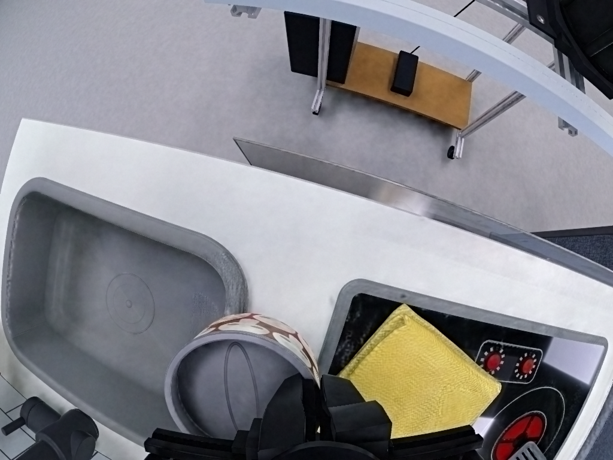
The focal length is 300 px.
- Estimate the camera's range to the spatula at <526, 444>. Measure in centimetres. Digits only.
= 16.0
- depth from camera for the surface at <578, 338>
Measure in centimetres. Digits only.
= 16.6
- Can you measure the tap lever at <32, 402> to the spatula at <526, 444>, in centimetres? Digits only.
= 42.3
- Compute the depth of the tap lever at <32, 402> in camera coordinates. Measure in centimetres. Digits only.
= 14.6
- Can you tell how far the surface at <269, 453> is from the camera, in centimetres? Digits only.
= 5.5
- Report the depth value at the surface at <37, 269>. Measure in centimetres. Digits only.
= 21.5
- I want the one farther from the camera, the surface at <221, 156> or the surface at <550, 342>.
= surface at <221, 156>
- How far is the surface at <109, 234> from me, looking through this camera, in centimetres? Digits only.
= 24.6
